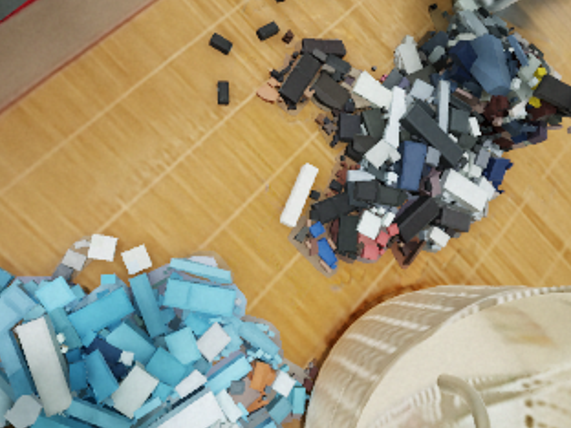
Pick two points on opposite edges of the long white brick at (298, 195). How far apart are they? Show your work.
Actual span ≈ 4.9 cm
Edge pixels: (286, 224), (311, 166)
Span in pixels = sqrt((311 - 286)^2 + (224 - 166)^2) = 63 px
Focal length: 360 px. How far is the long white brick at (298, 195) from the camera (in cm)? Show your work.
Distance = focal length * actual span / span in pixels = 360 * 4.9 / 63 = 28.0 cm
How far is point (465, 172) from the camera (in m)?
0.296
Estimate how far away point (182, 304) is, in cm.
23.7
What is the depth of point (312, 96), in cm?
29.2
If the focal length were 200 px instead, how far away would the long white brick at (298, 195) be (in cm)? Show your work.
Distance = focal length * actual span / span in pixels = 200 * 4.9 / 63 = 15.6 cm
